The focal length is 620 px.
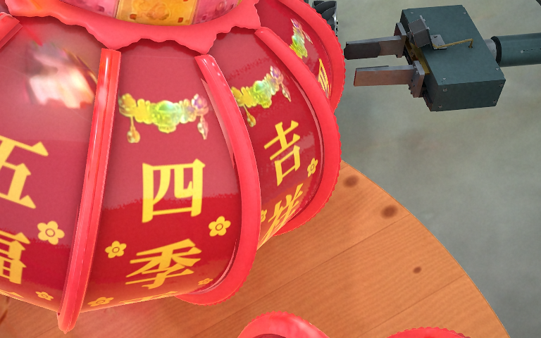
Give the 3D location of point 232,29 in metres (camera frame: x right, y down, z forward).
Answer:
(-0.036, -0.135, 0.592)

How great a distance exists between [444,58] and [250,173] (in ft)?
1.090

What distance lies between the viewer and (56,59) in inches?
19.46

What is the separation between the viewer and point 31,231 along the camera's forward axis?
494 mm

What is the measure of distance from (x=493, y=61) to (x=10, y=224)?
56.2cm

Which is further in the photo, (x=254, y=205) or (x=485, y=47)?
(x=485, y=47)

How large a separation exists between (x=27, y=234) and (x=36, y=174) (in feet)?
0.174

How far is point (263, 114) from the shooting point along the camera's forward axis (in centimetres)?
58.1

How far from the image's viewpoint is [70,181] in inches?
19.05

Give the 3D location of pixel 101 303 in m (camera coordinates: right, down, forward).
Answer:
(-0.157, 0.125, 0.573)

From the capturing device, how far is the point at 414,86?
0.747 metres

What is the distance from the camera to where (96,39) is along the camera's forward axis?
0.513 m

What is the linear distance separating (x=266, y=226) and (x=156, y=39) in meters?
0.213

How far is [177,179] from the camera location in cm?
52.2

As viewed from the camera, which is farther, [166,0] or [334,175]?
[334,175]

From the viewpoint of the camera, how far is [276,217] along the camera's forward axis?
0.632m

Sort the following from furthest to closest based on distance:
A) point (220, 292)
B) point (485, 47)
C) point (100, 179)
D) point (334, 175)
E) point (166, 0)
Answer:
1. point (485, 47)
2. point (334, 175)
3. point (220, 292)
4. point (166, 0)
5. point (100, 179)

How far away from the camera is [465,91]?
0.723 metres

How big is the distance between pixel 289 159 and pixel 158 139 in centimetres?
15.0

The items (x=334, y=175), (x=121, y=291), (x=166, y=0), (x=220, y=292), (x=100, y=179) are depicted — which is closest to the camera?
(x=100, y=179)

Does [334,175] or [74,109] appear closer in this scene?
[74,109]

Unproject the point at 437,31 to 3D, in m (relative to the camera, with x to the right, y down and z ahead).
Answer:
(0.211, -0.173, 0.775)

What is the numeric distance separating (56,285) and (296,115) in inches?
10.81
